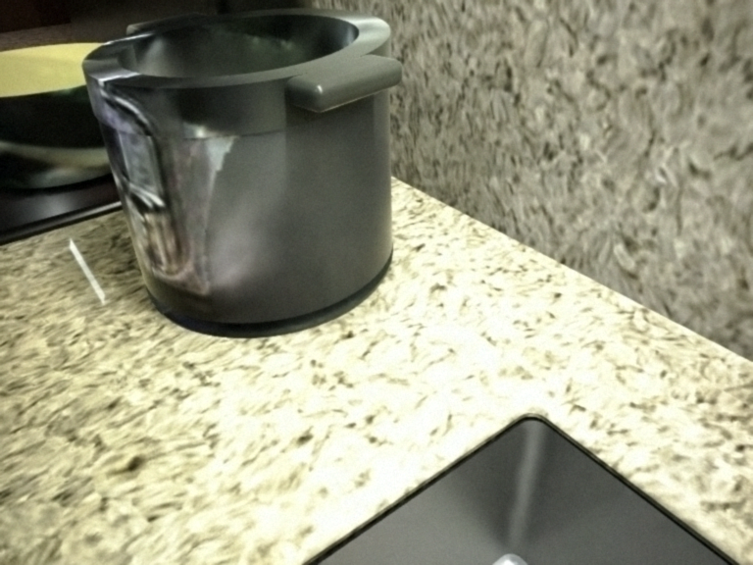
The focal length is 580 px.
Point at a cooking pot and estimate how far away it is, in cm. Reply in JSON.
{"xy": [209, 191], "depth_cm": 34.4}
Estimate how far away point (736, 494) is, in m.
0.288
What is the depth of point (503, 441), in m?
0.331
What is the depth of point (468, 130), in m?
0.495
